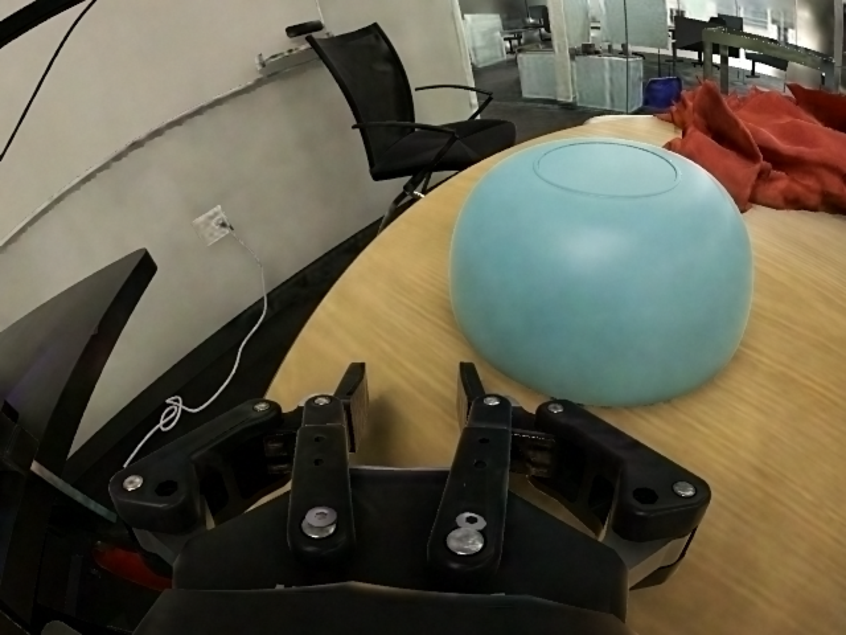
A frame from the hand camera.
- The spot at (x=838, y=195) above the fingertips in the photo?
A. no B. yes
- B
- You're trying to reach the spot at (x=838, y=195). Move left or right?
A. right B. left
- A
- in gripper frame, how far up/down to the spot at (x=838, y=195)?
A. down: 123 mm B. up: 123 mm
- B
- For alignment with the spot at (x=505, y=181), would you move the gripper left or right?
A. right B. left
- A
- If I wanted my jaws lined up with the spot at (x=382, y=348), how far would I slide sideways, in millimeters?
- left: 16 mm
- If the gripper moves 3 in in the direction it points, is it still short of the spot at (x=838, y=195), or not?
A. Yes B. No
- B
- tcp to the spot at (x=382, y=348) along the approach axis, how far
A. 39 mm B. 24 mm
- A
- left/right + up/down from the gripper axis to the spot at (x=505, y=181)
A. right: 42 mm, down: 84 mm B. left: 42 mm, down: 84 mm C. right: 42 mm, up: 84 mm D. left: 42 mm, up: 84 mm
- C
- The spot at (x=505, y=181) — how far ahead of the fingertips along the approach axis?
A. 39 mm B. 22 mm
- B
